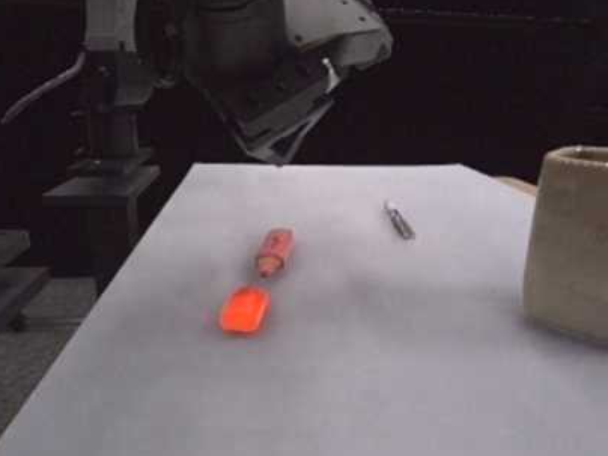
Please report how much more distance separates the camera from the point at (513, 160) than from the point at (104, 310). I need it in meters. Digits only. 1.694
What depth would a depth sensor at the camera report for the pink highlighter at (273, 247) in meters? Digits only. 0.420
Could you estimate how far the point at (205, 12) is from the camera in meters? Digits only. 0.260
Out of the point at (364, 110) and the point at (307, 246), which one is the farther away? point at (364, 110)
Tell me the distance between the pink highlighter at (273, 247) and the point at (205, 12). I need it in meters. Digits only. 0.207
